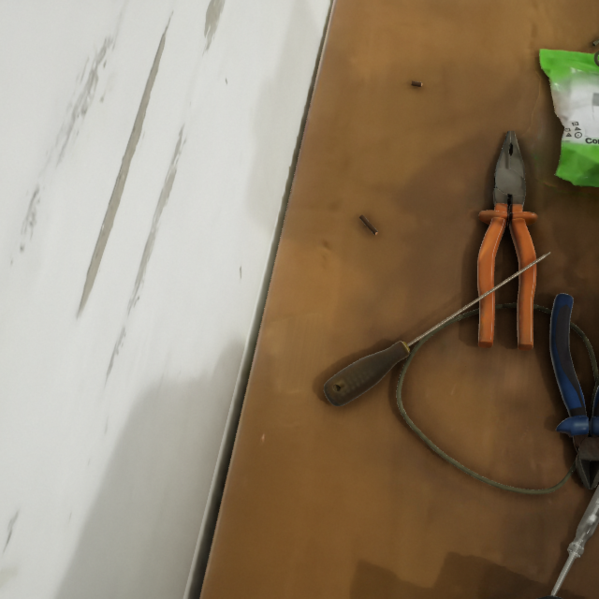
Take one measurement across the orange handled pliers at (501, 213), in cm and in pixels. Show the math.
Physical size ≈ 5.1 cm
Edge pixels: (479, 213), (538, 215)
Size in the image = √((538 - 479)² + (215 - 213)²) = 59 px
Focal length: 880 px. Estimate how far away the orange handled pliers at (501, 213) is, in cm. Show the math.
Depth = focal length × physical size / size in the image = 880 × 5.1 / 59 = 76.1 cm
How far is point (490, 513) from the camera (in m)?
0.71
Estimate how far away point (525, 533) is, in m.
0.70
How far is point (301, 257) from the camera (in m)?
0.80
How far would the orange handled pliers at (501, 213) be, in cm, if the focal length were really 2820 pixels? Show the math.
Depth = focal length × physical size / size in the image = 2820 × 5.1 / 59 = 243.8 cm
